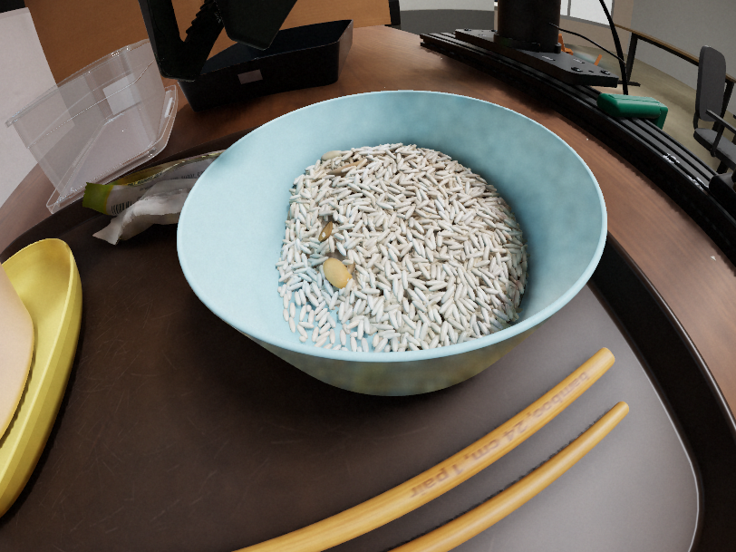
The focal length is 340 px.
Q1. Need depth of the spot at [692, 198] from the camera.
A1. 5.5 in

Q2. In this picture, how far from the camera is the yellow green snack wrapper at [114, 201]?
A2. 6.6 in

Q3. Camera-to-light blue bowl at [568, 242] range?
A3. 3.3 in

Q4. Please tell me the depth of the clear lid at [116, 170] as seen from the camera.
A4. 9.1 in

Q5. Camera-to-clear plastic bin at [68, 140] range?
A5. 7.5 in

